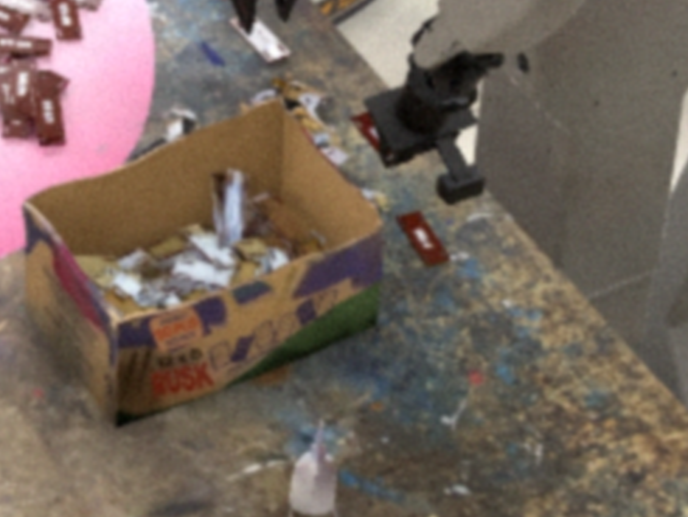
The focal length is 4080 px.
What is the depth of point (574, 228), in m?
4.614
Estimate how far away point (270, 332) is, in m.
4.038
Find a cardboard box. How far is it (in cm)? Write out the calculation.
Pixel: (245, 316)
Endpoints: (39, 327), (367, 196)
Size in pixels = sqrt((367 - 39)^2 + (327 - 196)^2) = 353 px
Real size ≈ 35.4 cm
Depth = focal length * real size / size in pixels = 4080 * 35.4 / 353 = 409.2 cm
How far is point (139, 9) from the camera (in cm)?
451.9
